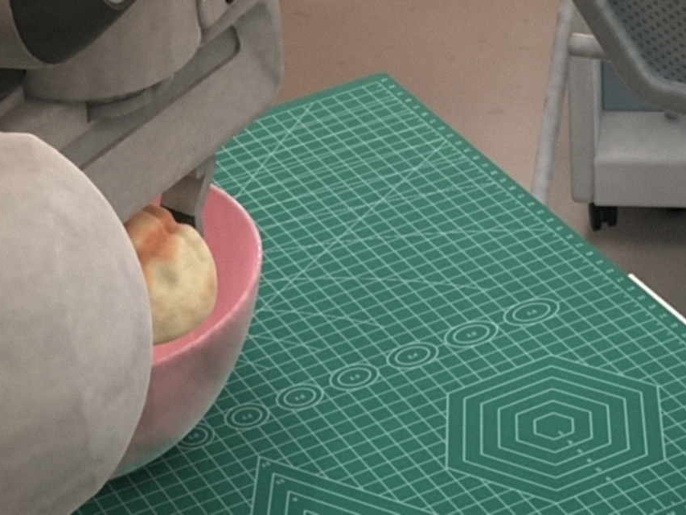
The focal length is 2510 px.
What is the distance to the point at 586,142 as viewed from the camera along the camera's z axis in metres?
2.674

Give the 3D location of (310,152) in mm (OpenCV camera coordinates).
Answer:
(-18, -60, 1439)

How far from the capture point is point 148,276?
102.7cm

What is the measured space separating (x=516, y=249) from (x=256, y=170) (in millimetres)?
173

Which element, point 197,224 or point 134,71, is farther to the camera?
point 197,224

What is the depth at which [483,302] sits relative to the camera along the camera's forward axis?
129.8cm

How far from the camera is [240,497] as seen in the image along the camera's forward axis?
1.177m

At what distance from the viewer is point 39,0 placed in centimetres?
82.9

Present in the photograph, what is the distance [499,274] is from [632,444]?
0.531ft

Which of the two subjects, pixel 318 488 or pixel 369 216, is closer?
pixel 318 488

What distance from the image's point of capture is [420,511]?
45.58 inches

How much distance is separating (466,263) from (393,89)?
7.75 inches

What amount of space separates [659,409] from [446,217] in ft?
0.685

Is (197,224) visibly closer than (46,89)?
No

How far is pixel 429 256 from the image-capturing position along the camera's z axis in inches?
52.68

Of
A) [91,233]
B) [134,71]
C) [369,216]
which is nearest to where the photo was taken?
[91,233]

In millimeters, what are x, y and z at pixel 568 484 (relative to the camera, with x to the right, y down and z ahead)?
(105, 105, 1166)

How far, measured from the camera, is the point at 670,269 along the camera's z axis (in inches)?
106.32

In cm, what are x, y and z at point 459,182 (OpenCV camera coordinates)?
(6.5, -4.2, 139.9)

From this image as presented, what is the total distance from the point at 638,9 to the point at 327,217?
32.62 inches

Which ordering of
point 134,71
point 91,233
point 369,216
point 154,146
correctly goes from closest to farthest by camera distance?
point 91,233
point 134,71
point 154,146
point 369,216

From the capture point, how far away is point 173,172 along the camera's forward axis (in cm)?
103.6

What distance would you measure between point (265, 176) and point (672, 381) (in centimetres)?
30.0
